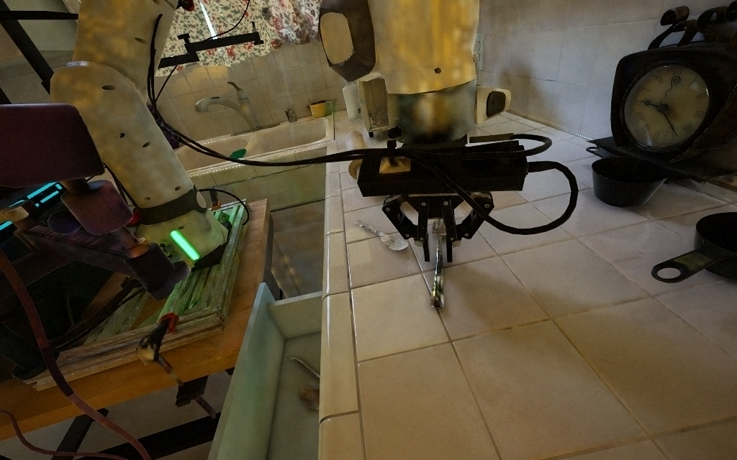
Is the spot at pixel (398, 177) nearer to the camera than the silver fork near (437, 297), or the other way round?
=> The spot at pixel (398, 177)
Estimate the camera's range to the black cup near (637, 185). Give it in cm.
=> 39.7 cm
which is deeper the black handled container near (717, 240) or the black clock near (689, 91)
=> The black clock
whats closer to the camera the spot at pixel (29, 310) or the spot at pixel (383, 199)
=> The spot at pixel (29, 310)
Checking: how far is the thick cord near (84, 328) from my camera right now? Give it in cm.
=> 50.5 cm
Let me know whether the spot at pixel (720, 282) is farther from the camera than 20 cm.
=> Yes
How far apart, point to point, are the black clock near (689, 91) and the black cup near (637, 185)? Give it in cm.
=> 15.9 cm
